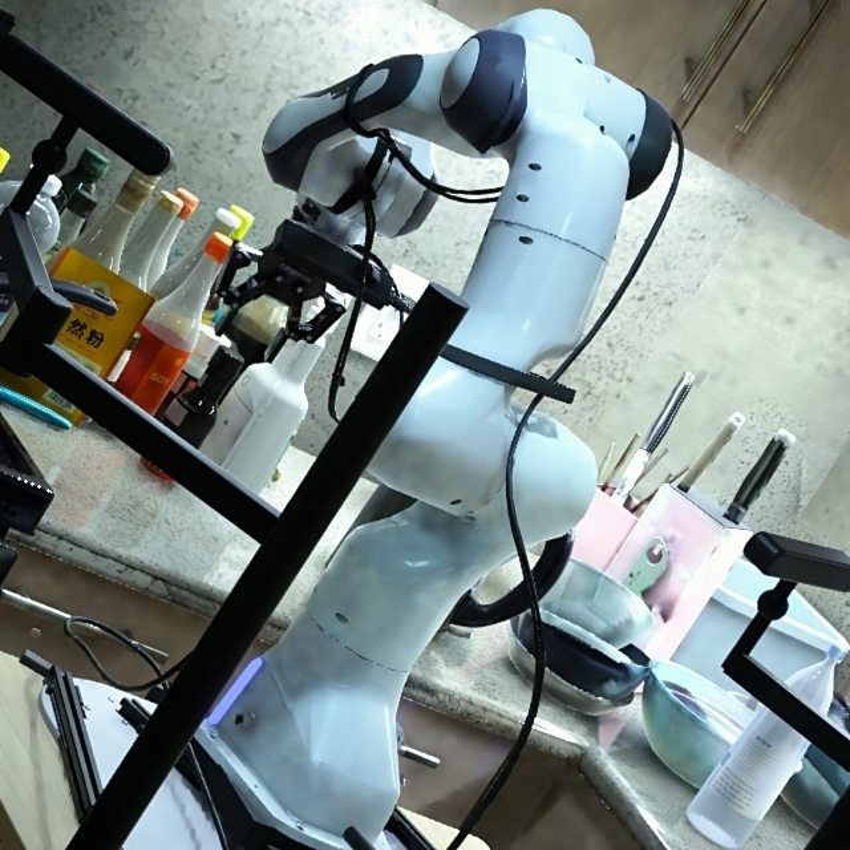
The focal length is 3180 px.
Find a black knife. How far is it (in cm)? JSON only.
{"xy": [772, 450], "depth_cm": 373.0}
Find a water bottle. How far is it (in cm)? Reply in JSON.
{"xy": [715, 804], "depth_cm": 340.2}
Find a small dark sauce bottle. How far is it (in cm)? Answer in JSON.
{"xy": [181, 417], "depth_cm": 340.3}
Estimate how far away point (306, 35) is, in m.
3.634
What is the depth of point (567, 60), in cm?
281.9
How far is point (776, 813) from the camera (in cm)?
366.7
